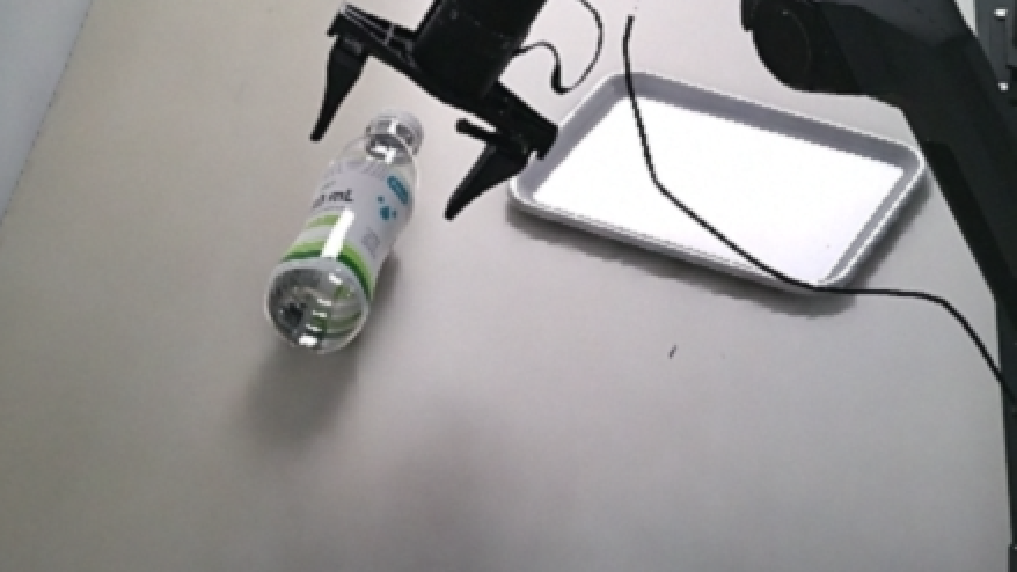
Question: Could you tell me the width of the clear bottle seen at (306, 295)?
Answer: Approx. 0.06m.

Question: How far into the scene is the clear bottle seen at (306, 295), counting from the camera?
Answer: Approx. 1.88m.

